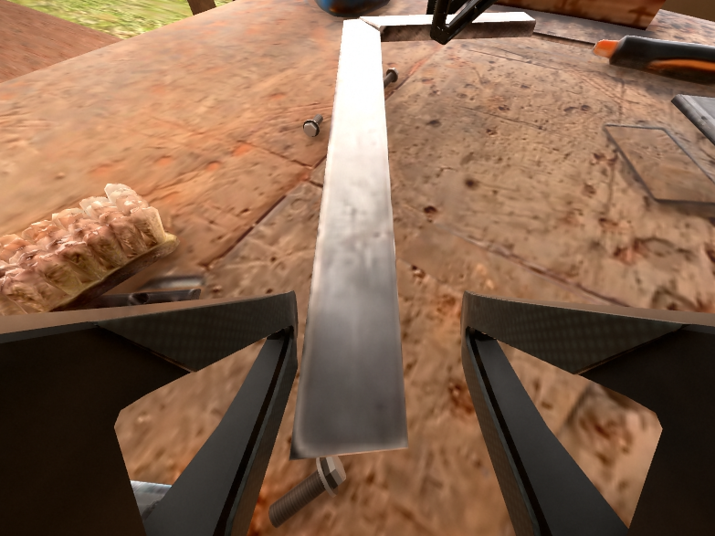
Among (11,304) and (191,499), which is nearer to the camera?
(191,499)

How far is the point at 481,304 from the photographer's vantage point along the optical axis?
2.62 inches

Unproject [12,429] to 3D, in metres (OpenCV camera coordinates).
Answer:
(-0.025, 0.012, 0.024)

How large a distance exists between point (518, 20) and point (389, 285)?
249mm

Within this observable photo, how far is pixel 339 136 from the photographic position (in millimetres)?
139

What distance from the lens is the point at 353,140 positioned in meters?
0.136

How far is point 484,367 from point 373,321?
0.033m

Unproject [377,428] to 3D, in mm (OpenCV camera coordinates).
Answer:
(6, 40, 74)

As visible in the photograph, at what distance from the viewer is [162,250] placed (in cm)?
15.8

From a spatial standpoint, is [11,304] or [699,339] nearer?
[699,339]

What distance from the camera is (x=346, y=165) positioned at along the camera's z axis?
12.7 centimetres

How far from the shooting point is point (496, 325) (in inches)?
2.33

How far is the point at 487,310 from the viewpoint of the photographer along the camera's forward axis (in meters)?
0.064

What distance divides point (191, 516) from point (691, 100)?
42.7 centimetres

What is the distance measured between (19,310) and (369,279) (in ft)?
0.483

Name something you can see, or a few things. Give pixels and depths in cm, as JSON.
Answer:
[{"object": "orange black screwdriver", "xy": [708, 62], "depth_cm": 23.3}, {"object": "bumpy rectangular block", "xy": [5, 275], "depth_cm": 12.1}, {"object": "metal square ruler", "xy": [356, 194], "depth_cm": 11.7}, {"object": "flanged bolt", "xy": [286, 504], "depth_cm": 10.3}]

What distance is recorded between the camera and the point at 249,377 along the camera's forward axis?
0.072 meters
